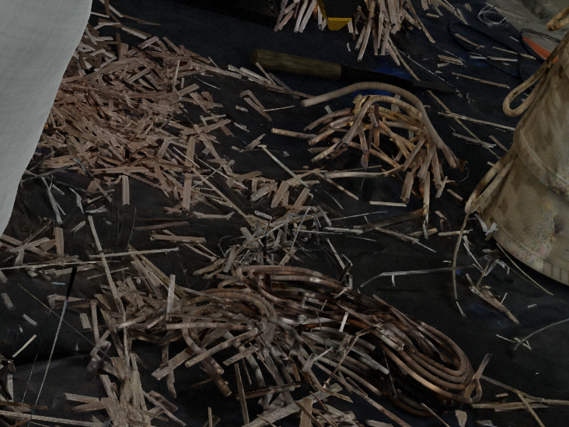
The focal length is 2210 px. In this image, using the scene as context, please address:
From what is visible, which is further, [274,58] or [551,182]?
[274,58]

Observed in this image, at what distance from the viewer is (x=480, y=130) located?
3.457 metres

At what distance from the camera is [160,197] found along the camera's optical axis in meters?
2.931

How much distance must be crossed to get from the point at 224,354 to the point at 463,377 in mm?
291

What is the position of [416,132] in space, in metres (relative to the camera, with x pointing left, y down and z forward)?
(-0.197, -0.121, 3.303)

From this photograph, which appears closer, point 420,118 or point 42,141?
point 42,141

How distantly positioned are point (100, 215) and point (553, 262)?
649 mm

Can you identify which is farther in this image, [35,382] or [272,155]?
[272,155]

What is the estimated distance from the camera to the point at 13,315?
101.44 inches

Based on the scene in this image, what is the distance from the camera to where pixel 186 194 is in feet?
9.625

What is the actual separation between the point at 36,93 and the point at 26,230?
1011 millimetres

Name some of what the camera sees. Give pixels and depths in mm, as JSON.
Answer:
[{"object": "wooden handled knife", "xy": [308, 65], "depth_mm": 3387}, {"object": "long curved strand", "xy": [380, 85], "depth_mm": 3341}]

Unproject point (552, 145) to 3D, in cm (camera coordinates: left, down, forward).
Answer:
(-36.7, -9.4, 302.0)

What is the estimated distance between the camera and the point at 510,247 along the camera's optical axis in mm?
3085

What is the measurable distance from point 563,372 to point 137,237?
1.920 feet

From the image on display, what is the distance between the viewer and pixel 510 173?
10.185ft

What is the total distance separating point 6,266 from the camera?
266.2 centimetres

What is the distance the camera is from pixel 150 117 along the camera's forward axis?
3.114 meters
